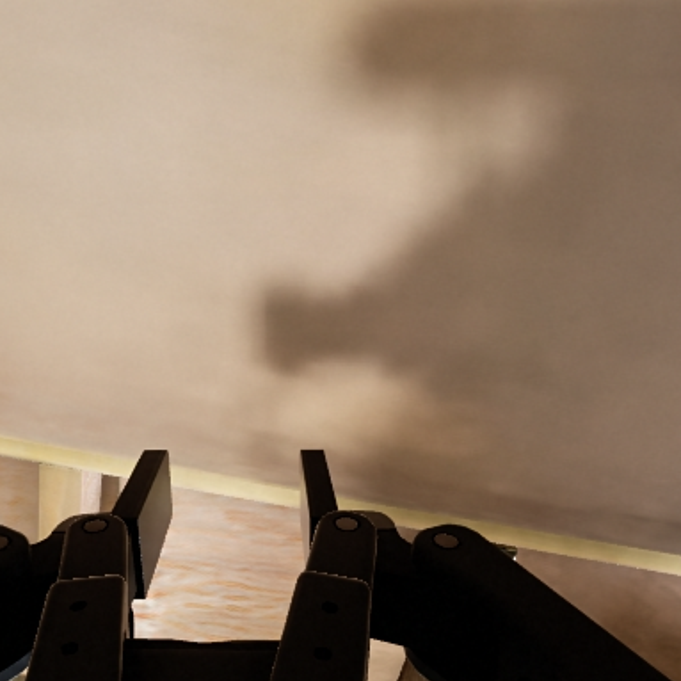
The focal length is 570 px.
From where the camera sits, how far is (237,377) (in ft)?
0.816

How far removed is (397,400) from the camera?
0.261 m

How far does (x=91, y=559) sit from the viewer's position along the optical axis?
0.312 ft

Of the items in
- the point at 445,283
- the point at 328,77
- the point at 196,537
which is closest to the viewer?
the point at 328,77

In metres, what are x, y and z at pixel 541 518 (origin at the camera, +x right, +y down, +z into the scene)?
(0.095, 0.087, 0.289)

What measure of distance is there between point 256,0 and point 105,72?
0.061 meters

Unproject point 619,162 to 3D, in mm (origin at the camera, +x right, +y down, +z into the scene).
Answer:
(103, -67, 238)

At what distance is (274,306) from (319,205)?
0.148 feet

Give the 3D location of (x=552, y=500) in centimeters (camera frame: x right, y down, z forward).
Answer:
(9.9, 7.7, 28.6)

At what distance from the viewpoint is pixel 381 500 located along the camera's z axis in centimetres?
27.7

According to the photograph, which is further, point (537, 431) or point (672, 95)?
point (537, 431)

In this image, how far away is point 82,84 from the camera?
205 millimetres

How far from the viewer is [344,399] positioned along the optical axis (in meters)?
0.258

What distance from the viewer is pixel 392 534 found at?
0.396 feet

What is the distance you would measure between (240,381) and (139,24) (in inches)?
5.67

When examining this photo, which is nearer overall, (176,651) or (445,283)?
(176,651)

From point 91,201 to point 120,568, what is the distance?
16.9 centimetres

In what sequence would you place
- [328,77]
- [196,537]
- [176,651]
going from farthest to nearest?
[196,537], [328,77], [176,651]

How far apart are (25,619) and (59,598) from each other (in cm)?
3.0

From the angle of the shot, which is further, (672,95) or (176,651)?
(672,95)

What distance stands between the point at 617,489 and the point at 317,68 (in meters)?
0.232

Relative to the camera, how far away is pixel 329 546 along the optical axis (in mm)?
104

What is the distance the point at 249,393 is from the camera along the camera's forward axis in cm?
25.2
